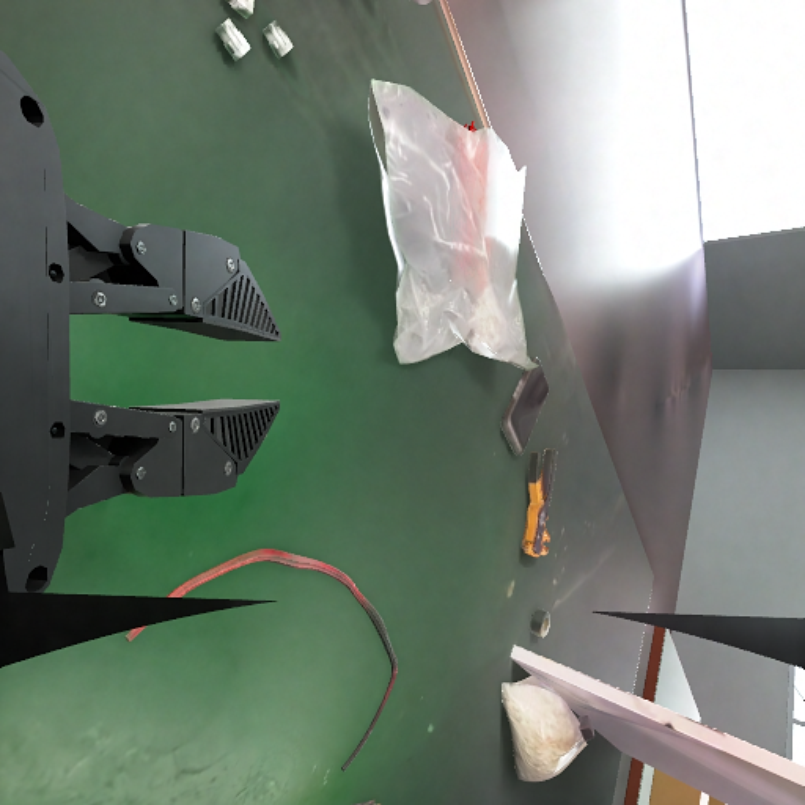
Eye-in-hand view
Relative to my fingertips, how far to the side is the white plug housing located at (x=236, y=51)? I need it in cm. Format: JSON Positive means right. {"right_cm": -5}
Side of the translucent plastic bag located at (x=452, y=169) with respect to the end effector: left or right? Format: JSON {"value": "right"}
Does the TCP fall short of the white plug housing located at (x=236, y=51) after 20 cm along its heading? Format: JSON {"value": false}
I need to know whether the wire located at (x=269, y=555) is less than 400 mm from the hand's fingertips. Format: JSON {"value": true}
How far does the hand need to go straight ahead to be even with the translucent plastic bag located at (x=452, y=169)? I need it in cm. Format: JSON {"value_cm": 20}
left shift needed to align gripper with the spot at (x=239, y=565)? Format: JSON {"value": true}
